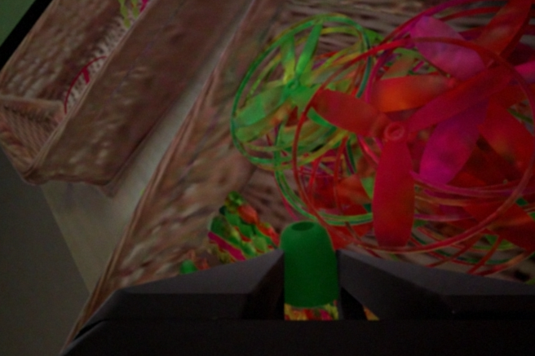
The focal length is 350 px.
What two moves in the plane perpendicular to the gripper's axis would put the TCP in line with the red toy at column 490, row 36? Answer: 0.108 metres right / 0.090 metres up.
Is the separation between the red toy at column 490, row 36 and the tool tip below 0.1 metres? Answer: No.
